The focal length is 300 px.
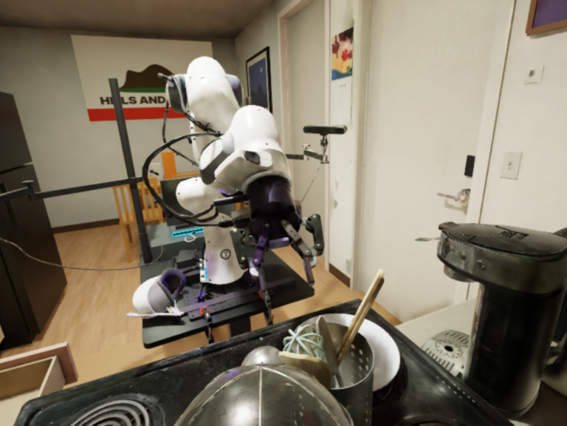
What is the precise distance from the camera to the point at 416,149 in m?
1.760

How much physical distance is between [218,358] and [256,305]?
0.399 meters

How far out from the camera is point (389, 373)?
559mm

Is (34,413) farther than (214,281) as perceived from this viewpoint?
No

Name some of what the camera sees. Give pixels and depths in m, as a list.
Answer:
- black coffee machine [511,348]: 0.508 m
- teal whisk [295,336]: 0.362 m

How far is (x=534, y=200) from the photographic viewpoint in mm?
1198

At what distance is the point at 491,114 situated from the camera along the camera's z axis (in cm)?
128.4

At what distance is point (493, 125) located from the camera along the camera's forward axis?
50.49 inches

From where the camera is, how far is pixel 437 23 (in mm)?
1516

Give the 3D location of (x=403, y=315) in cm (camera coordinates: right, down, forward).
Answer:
(82.7, 70.9, 208.1)

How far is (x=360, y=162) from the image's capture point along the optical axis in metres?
2.204

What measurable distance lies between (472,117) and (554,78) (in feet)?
1.158

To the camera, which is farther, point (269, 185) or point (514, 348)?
point (514, 348)

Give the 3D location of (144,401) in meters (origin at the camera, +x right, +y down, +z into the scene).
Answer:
(-0.258, 0.347, 0.547)

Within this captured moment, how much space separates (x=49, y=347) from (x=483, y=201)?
67.54 inches

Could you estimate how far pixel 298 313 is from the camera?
2.253 metres

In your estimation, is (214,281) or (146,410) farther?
(214,281)

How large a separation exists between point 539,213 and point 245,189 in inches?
50.12
